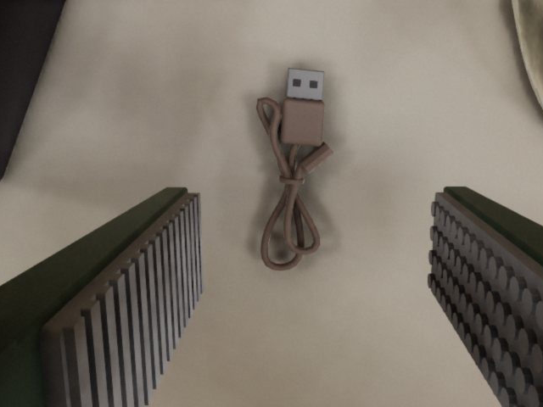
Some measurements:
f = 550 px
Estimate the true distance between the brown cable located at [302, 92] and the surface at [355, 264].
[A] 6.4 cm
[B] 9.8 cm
[A]
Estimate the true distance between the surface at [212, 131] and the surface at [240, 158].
1.4 cm
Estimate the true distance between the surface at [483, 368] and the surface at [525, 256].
2.0 cm
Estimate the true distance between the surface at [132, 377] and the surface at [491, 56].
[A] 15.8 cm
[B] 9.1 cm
[A]
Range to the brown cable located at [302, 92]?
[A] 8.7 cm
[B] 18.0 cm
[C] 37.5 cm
[B]
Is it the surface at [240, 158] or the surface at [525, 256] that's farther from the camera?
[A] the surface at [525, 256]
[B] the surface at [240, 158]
[B]
